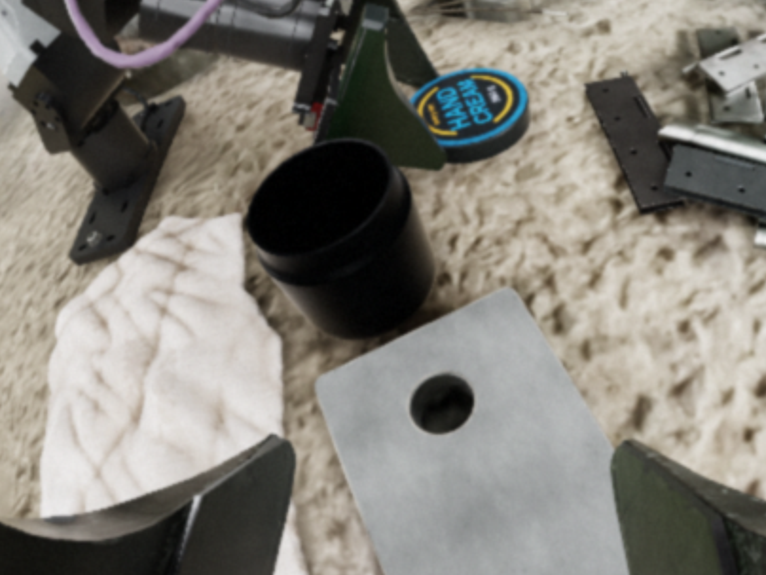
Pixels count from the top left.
Going 300 mm along the direction the fingers point: short of the black jar at x=323, y=217 still? Return a boolean.
Answer: False
How far left or right should I steer the arm to line up with the black jar at x=323, y=217? Give it in millimeters.
Answer: Estimate: 74 mm left.
From the tips of the fingers, how far is it to the dark steel hinge at x=643, y=158? Give it in millimeters.
Answer: Close to 242 mm.
how far till the fingertips are even with the loose hinge at x=711, y=141
Give it in millimeters.
Answer: Close to 211 mm.
What's the approach-axis offset to the surface at x=564, y=454 from the fingertips? Give it in millimeters.
Answer: Still 43 mm.
How far should the hand move laterally to line up with the loose hinge at x=711, y=141? Give it in millimeters.
Answer: 158 mm right or so.
Could you estimate how far the surface at x=346, y=40 is from the fingertips of the gripper? Give it in millimeters.
Answer: The fingertips are 325 mm from the surface at x=346, y=40.
